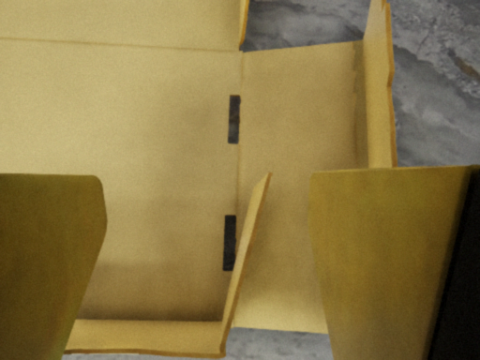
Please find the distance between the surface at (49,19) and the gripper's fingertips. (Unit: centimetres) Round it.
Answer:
11
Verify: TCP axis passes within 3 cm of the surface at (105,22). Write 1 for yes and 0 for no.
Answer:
0
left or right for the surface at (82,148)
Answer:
left
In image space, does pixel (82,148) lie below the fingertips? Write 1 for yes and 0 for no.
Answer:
0
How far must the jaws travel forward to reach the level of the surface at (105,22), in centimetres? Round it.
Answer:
8
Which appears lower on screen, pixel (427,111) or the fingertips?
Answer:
the fingertips
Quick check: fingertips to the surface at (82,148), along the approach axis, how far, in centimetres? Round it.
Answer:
5
